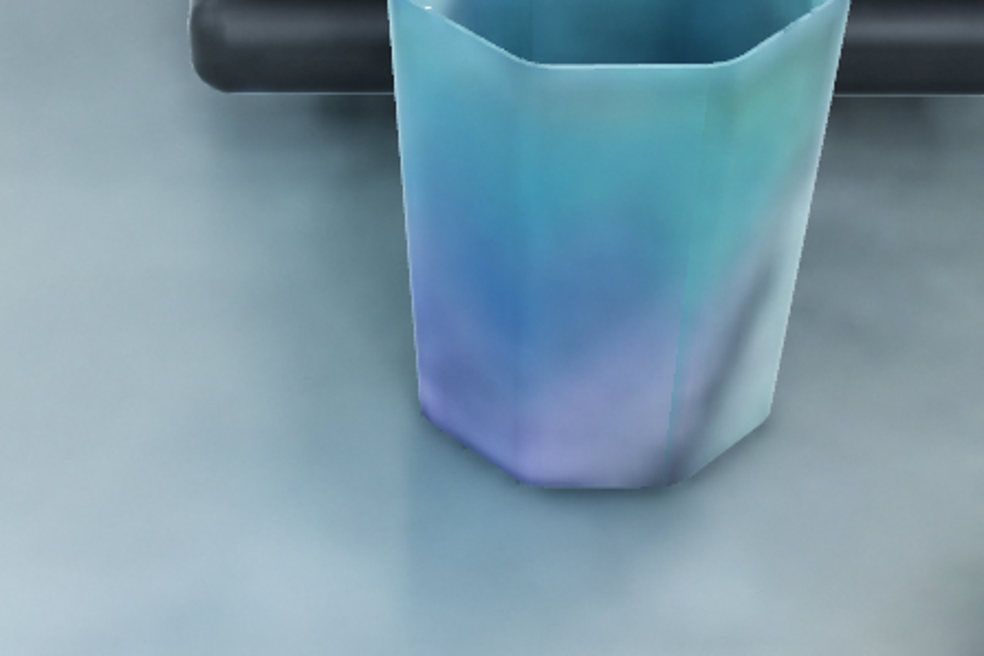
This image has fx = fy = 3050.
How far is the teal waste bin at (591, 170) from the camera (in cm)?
149.6
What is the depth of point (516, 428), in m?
1.56
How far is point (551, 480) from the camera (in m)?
1.58
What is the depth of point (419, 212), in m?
1.52
